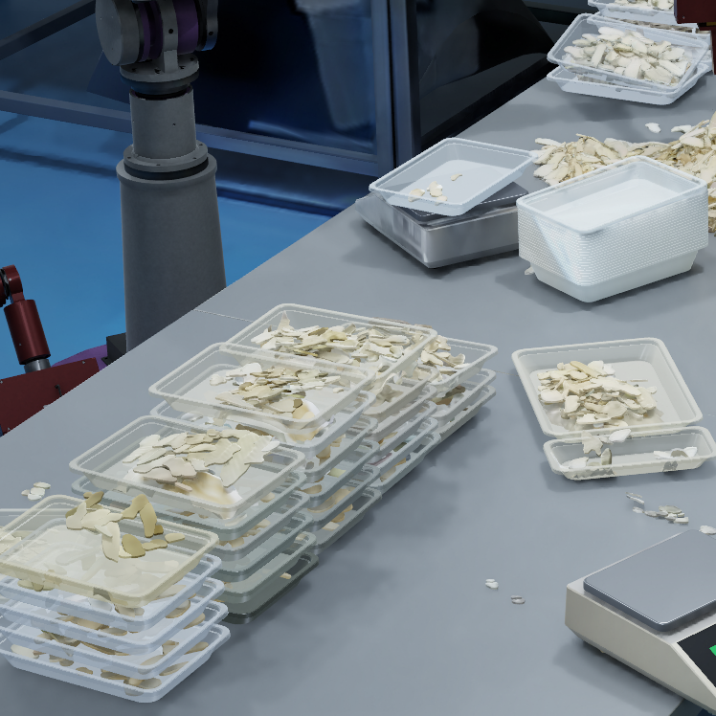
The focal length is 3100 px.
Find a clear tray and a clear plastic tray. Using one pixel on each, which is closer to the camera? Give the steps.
Clear tray: at (618, 66), depth ≈ 514.0 cm
Clear plastic tray: at (445, 156), depth ≈ 465.5 cm
Comparison: 465.5 < 514.0
Closer: clear plastic tray
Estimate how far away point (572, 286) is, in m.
4.382
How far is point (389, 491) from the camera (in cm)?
386.3
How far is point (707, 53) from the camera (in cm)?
525.7
